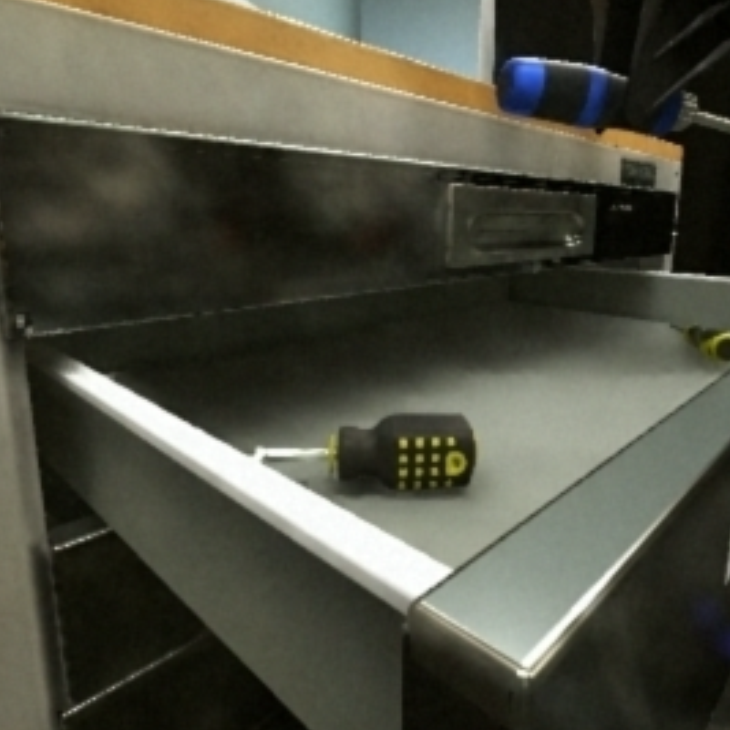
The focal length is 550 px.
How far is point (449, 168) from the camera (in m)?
0.336
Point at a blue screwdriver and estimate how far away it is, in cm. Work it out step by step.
Location: (586, 107)
Edge pixels: (498, 85), (622, 101)
Span in pixels = √((622 - 498)² + (101 - 85)²) = 125 px
Physical span ≈ 7.4 cm
Distance from the camera = focal length · physical span / span in pixels = 550 · 7.4 / 125 = 32.6 cm
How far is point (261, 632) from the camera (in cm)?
14.0
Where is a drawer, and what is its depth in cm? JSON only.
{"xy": [151, 225], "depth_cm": 21.1}
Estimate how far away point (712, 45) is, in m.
0.322
